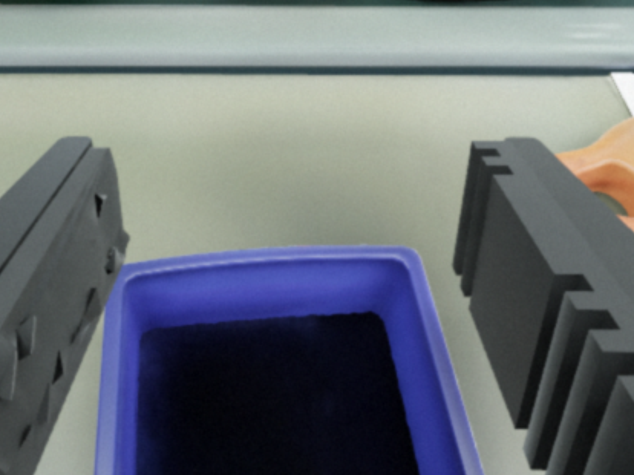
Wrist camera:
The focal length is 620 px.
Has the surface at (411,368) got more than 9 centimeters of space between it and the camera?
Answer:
yes
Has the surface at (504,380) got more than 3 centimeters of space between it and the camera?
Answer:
yes
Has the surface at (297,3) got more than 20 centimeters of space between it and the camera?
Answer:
yes
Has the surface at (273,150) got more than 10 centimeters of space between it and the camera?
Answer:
yes
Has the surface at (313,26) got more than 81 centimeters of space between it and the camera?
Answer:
no
